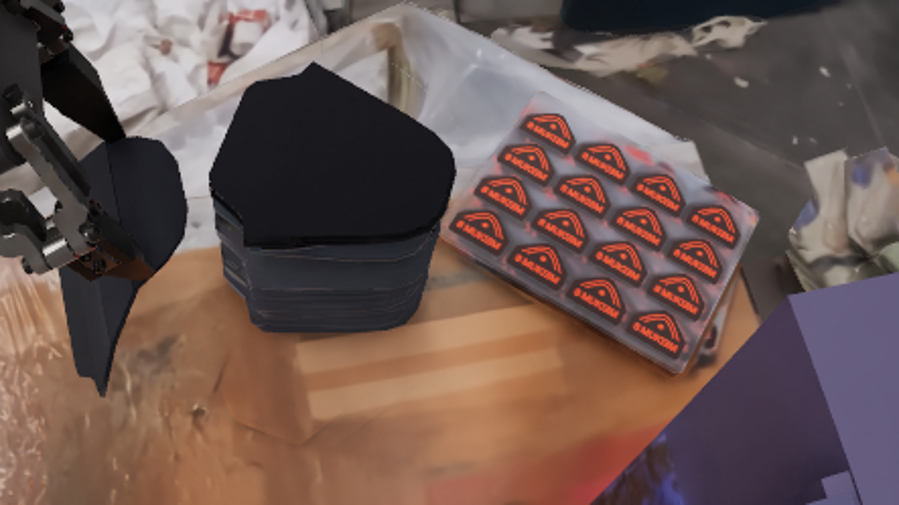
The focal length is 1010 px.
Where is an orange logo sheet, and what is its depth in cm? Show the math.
Pixel: (516, 209)
Edges: (483, 159), (722, 295)
Size in the image = √((722 - 483)² + (295 - 159)²) = 275 px
Actual size ≈ 18.0 cm
Depth = focal length × actual size / size in the image = 1010 × 18.0 / 275 = 66.1 cm
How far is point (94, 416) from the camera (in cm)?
55.1
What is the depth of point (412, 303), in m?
0.601
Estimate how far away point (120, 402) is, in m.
0.558
